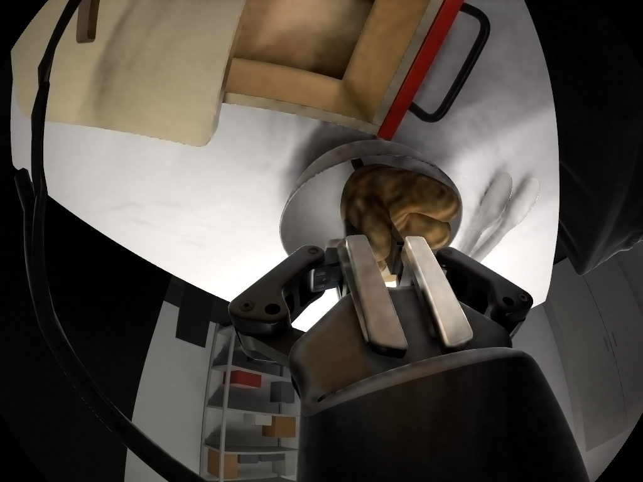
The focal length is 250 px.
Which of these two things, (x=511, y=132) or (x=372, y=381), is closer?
(x=372, y=381)

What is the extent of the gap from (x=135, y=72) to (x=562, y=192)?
569 millimetres

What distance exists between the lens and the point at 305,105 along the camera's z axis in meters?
0.107

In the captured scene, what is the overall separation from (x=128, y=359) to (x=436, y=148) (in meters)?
0.788

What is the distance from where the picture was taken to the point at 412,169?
0.232 meters

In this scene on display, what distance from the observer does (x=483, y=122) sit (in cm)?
19.3

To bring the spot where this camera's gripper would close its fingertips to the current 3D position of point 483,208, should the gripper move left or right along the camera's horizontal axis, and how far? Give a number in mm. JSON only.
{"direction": "right", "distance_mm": 168}

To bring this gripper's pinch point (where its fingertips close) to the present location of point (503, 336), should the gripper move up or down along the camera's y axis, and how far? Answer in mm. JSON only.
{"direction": "down", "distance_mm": 43}

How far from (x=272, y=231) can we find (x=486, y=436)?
11.95 inches

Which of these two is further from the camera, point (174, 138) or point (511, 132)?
point (511, 132)

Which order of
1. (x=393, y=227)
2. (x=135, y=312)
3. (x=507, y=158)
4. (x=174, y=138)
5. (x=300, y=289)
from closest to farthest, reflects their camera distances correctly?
1. (x=174, y=138)
2. (x=300, y=289)
3. (x=393, y=227)
4. (x=507, y=158)
5. (x=135, y=312)

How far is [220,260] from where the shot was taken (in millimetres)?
359

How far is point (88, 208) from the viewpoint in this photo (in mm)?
264

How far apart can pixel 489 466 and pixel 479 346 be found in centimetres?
5.8

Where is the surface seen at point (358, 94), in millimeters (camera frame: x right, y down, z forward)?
(23, -91, 137)

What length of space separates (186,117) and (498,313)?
0.159 m

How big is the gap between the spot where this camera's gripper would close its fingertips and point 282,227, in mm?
81

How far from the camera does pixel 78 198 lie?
0.247 metres

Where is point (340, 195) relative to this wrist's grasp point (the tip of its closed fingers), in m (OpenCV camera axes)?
(-0.013, -0.041, 0.090)

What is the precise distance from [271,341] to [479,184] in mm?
284

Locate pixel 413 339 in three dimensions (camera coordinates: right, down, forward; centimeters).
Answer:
(3.1, 3.3, 7.6)

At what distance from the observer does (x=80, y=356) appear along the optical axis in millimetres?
362

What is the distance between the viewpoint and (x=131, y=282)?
0.581 meters

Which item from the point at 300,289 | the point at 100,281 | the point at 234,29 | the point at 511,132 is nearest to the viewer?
the point at 234,29

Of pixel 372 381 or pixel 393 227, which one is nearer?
pixel 372 381

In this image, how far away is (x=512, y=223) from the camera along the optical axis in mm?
266

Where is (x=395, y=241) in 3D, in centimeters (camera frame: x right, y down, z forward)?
(4.3, 0.1, 13.9)
